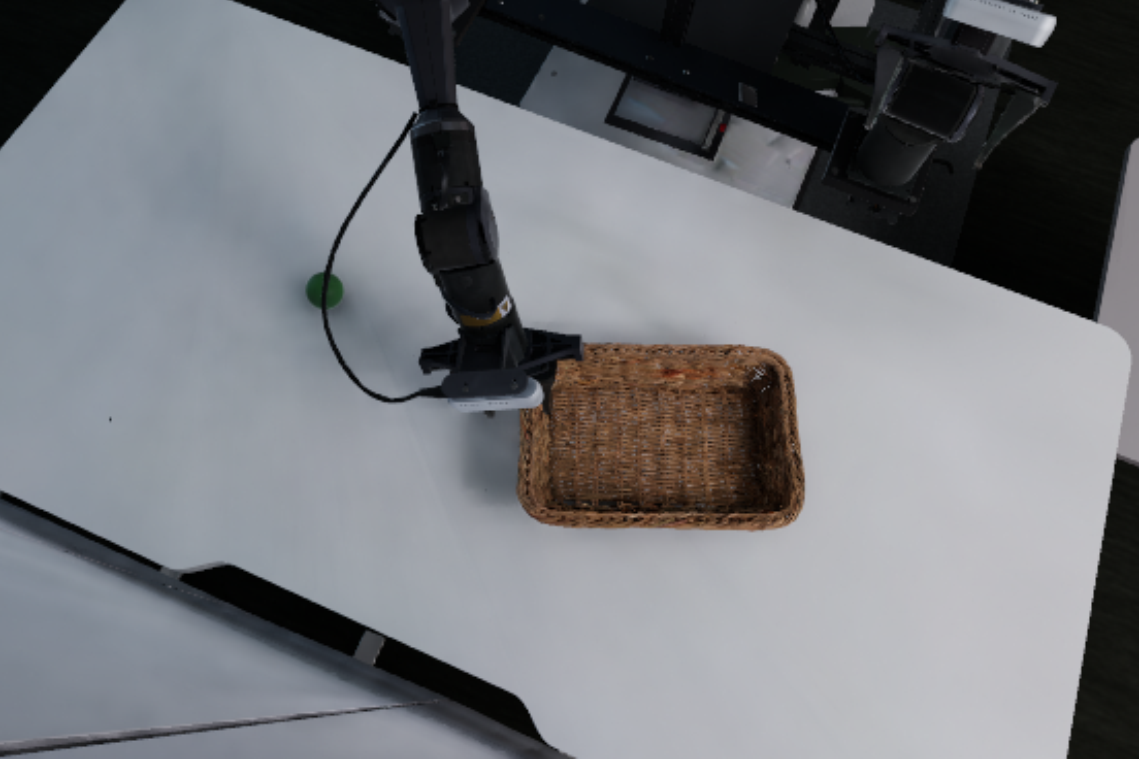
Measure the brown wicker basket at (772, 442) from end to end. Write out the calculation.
Physical size ≈ 29.9 cm
Opposite edges: (520, 433), (800, 439)
Size in the image = √((800 - 520)² + (439 - 433)²) = 280 px
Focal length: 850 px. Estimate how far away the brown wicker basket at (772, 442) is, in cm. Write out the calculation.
Distance from the camera = focal length × physical size / size in the image = 850 × 29.9 / 280 = 90.8 cm
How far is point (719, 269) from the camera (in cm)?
106.0
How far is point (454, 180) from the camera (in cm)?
71.8
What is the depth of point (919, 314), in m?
1.046
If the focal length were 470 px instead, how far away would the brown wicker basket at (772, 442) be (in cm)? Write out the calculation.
Distance from the camera = focal length × physical size / size in the image = 470 × 29.9 / 280 = 50.2 cm
